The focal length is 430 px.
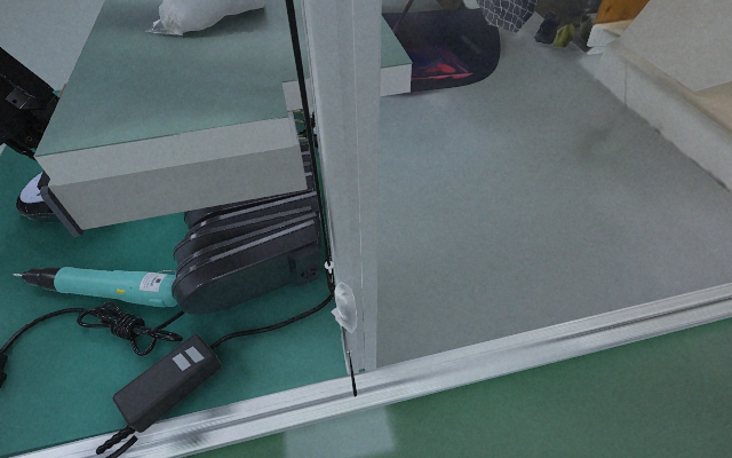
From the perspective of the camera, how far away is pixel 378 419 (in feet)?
1.55

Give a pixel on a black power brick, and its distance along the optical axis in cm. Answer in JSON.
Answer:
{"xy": [167, 388], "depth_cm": 46.3}

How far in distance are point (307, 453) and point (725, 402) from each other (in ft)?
1.50

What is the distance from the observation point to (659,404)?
47.2 cm

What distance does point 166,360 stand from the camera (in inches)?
19.09

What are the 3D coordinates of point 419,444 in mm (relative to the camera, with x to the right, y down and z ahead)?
(56, 227, 454)

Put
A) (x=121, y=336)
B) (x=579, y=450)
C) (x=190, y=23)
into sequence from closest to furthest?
1. (x=190, y=23)
2. (x=579, y=450)
3. (x=121, y=336)

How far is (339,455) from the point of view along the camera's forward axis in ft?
1.48

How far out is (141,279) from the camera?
1.803ft

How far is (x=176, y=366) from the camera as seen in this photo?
0.48 metres

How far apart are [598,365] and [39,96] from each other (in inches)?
30.06

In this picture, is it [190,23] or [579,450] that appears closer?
[190,23]

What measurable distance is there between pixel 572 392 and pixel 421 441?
0.593ft

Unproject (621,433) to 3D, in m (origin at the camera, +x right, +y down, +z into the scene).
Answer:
(0.270, 0.215, 0.454)

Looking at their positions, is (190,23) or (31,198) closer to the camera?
(190,23)

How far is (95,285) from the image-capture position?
0.56 meters

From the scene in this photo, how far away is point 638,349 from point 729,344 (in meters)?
0.11

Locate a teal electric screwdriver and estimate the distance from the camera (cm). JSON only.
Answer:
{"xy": [87, 282], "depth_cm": 56.1}

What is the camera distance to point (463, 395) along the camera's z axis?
48.7 cm

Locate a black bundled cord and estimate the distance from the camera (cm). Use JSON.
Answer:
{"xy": [121, 318], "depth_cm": 53.0}
